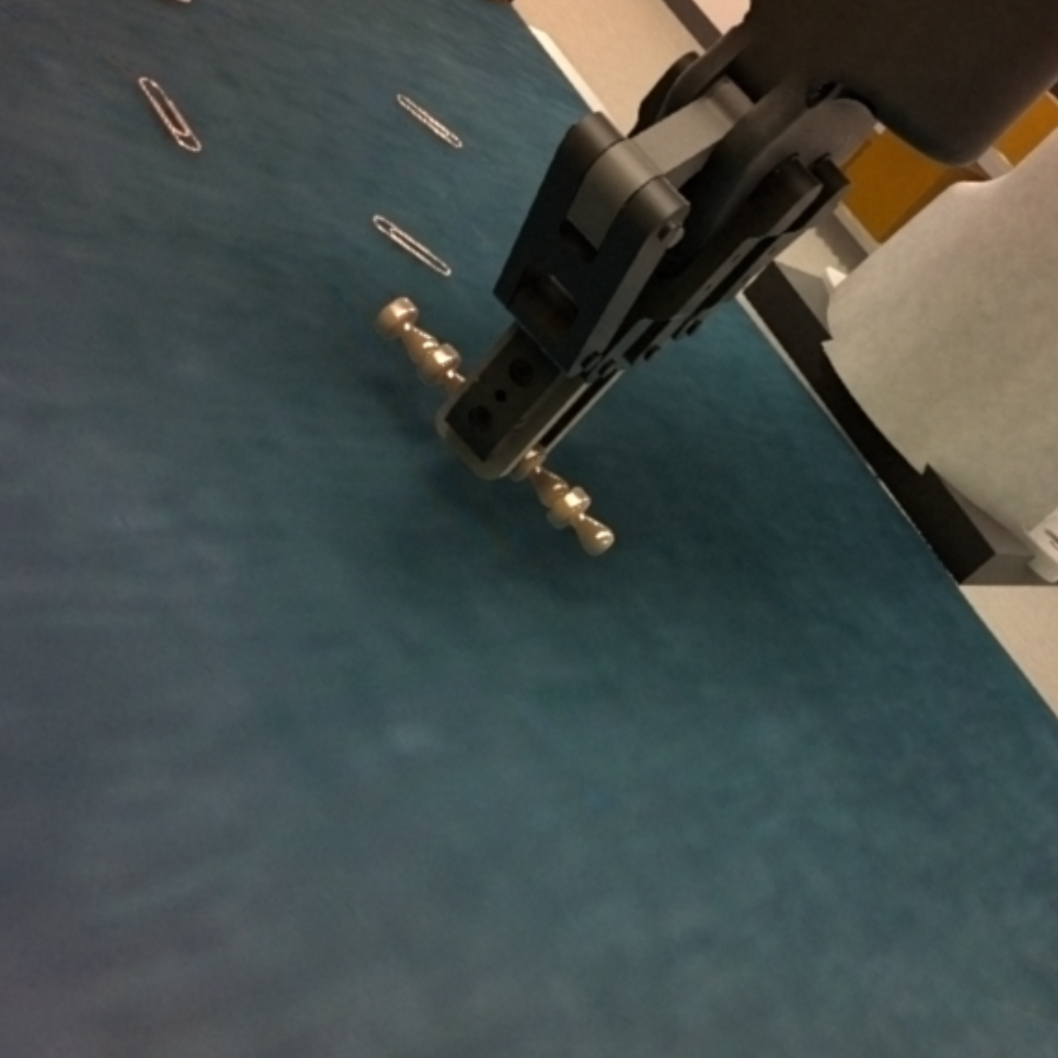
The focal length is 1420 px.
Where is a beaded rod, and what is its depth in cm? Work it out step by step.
Position in the image: (569, 506)
Edge pixels: (523, 459), (606, 549)
Span in the image = sqrt((606 - 523)^2 + (549 - 459)^2) = 122 px
Physical span: about 3.0 cm
Distance from the camera = focal length * physical span / span in the image = 1420 * 3.0 / 122 = 34.9 cm
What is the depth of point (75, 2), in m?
0.40
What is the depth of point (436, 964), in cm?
25.2
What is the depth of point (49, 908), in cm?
20.8
